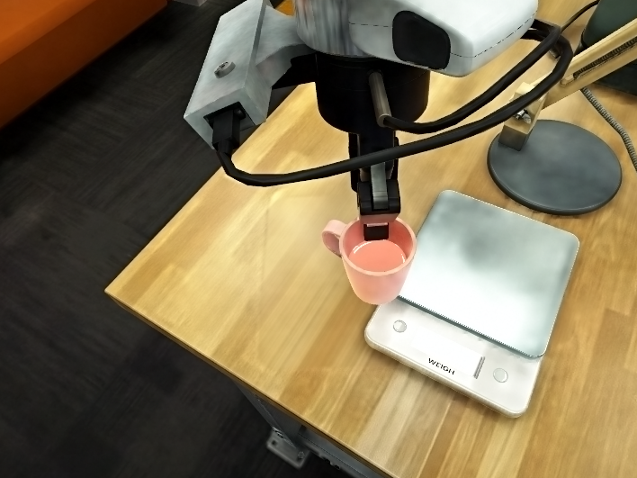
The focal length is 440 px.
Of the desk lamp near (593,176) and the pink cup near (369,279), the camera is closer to the pink cup.
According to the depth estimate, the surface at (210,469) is 1.038 meters from the camera.
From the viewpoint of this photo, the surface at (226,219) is 0.528 meters away.
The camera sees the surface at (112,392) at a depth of 1.159 meters.
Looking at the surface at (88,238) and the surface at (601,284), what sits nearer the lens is the surface at (601,284).
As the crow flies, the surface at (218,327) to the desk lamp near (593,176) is 0.448 meters.
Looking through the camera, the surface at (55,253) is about 1.426 meters away.
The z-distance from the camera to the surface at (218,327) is 0.451 meters.
